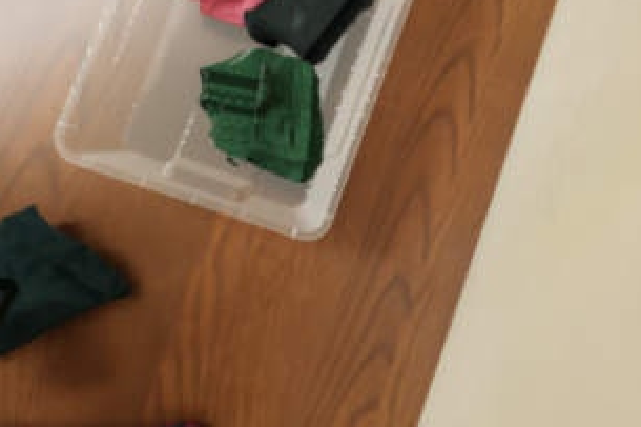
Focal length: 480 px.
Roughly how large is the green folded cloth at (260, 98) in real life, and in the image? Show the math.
Physical span ≈ 14.3 cm
Opposite edges: (260, 46), (260, 168)
Span in pixels = 168 - 46 = 122 px
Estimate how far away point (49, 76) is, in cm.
56.4
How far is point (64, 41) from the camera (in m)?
0.568
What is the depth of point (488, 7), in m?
0.685
